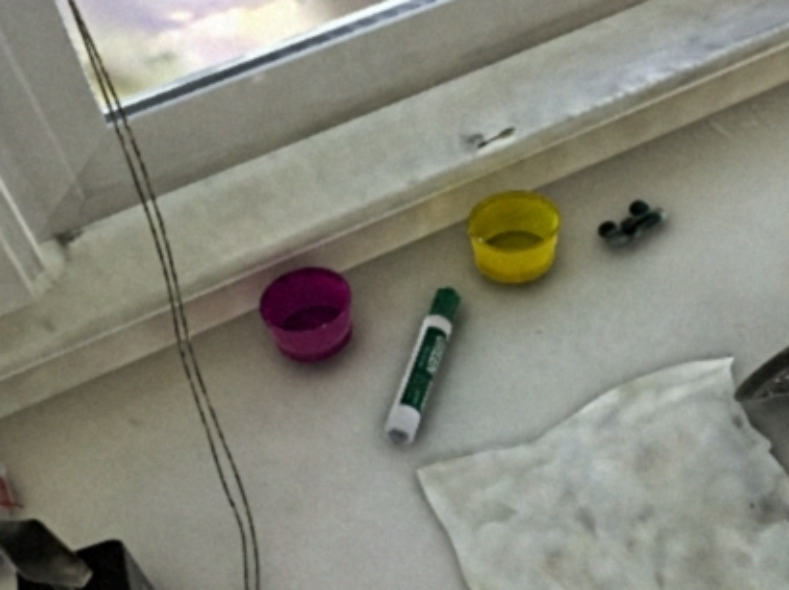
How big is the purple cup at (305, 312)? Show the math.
True size ~ 6.5 cm
Opposite edges: (303, 267), (309, 362)
Apparent size = sqrt((309 - 303)**2 + (362 - 267)**2) = 95 px
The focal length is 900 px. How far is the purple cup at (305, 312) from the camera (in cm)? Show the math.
Depth = focal length * true size / apparent size = 900 * 6.5 / 95 = 61.6 cm
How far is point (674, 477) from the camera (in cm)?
46.5
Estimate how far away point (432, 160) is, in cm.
57.7
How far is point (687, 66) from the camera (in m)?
0.596
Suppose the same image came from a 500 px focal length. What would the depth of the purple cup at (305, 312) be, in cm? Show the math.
Depth = focal length * true size / apparent size = 500 * 6.5 / 95 = 34.2 cm
